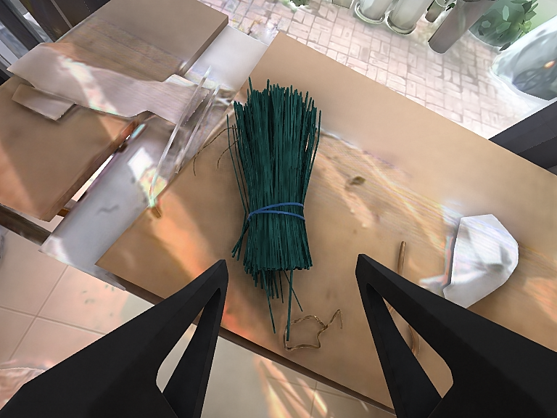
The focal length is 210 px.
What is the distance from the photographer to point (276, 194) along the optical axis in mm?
131

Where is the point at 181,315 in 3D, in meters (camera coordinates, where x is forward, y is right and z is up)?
(0.067, -0.032, -0.035)

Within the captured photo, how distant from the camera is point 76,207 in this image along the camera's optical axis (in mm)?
164

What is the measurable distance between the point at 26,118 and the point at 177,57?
0.14 meters

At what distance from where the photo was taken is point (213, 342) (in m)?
0.09

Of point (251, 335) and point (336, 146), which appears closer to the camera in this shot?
point (251, 335)

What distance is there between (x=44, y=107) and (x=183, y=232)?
160 millimetres

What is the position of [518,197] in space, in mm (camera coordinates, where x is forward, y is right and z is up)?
(224, 260, 12)

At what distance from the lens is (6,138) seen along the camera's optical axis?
163mm

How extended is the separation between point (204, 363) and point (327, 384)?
115 millimetres

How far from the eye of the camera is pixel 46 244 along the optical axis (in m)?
0.15

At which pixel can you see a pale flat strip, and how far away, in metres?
(116, 84), 0.186 metres

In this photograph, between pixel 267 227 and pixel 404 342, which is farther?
pixel 267 227

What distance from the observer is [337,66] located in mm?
239

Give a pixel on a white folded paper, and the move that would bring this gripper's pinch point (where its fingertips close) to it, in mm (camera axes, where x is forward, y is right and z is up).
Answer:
(479, 247), offset (66, 168, -2)

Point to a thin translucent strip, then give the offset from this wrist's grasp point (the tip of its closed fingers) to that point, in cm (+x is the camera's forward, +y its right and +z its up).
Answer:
(175, 130), offset (6.3, -9.5, 9.9)

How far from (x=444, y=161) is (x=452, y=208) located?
5.4cm

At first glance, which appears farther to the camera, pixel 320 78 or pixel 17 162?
pixel 320 78

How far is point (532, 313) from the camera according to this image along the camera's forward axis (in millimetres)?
183

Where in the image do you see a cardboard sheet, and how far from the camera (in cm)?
[42, 186], 15.7 cm

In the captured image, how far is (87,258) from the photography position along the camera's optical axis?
0.508 ft
